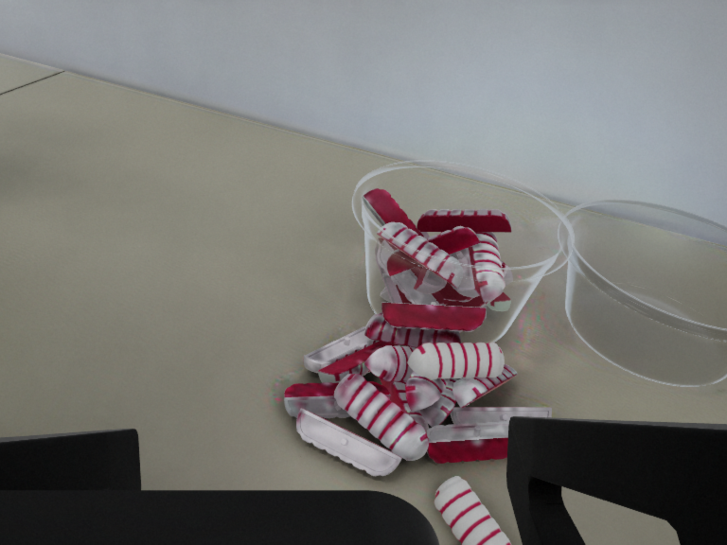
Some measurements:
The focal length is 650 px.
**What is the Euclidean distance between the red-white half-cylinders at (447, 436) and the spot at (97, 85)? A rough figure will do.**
About 52 cm apart.

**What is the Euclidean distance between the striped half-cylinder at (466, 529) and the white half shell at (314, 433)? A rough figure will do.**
About 8 cm apart.

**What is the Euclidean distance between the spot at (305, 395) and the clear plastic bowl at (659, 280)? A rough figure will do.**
About 28 cm apart.

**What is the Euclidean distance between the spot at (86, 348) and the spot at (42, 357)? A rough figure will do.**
About 2 cm apart.

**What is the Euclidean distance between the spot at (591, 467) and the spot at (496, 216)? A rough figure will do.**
About 28 cm apart.

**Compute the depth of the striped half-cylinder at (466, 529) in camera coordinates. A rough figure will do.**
Its depth is about 27 cm.

